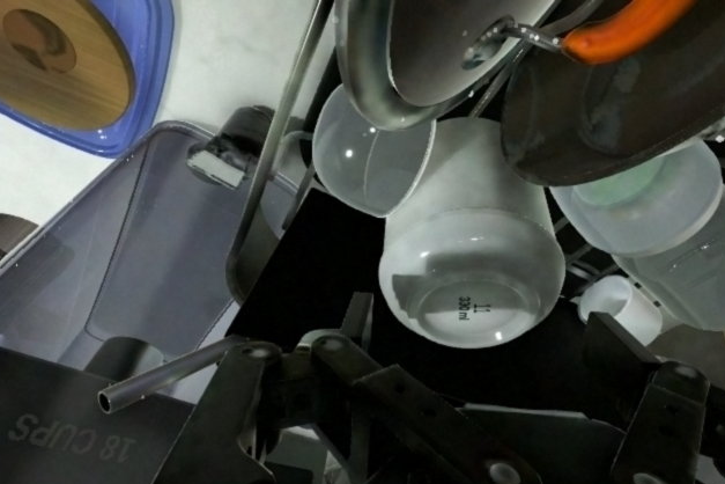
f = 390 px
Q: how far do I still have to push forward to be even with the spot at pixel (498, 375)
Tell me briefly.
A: 3.1 cm more.
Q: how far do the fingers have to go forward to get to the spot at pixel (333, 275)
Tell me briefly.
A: Close to 3.5 cm.
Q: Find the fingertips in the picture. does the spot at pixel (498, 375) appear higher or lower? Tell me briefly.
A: In the picture, the spot at pixel (498, 375) appears lower than the fingertips.
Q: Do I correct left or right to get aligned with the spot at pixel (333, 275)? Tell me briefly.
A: Looks like left.
